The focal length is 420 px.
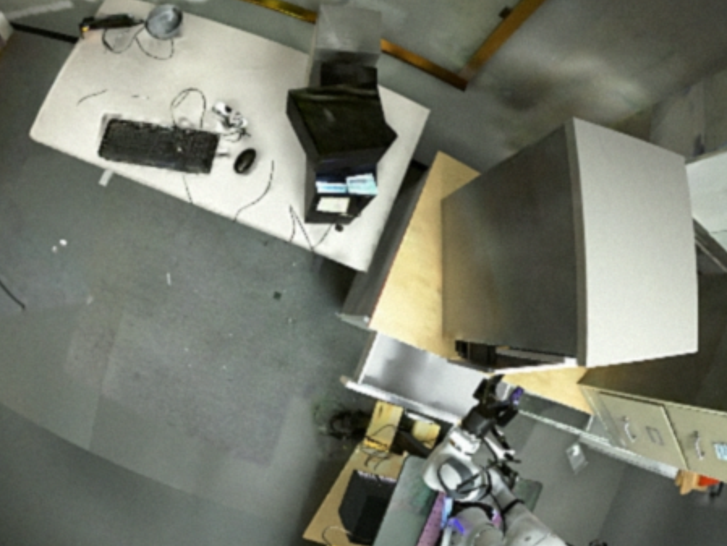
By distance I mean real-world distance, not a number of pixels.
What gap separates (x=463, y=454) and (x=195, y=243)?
166.0 centimetres

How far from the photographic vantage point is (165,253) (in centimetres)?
197.9

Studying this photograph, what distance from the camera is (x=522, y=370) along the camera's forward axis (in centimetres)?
98.7

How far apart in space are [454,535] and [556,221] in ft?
3.513

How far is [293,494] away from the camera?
1991 millimetres

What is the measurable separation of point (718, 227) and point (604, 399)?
2.404 ft

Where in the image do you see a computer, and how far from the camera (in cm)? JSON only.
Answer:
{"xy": [355, 187], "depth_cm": 105.7}

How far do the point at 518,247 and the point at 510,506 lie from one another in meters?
0.620

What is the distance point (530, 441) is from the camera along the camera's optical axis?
2307 mm

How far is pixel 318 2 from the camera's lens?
1.236 metres

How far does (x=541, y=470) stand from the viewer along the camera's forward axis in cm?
230.8

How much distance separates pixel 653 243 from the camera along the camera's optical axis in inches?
28.02

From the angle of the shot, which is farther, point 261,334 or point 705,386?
point 261,334

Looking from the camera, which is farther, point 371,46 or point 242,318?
point 242,318

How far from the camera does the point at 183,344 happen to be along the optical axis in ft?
6.423

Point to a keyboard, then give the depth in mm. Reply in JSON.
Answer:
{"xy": [117, 140], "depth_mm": 1307}

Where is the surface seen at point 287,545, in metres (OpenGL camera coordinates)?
(-0.460, -1.497, -1.948)

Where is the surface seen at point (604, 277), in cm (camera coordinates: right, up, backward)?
(44.0, -0.5, -67.2)

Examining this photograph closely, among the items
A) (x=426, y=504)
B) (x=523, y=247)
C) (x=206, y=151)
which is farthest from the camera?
(x=206, y=151)
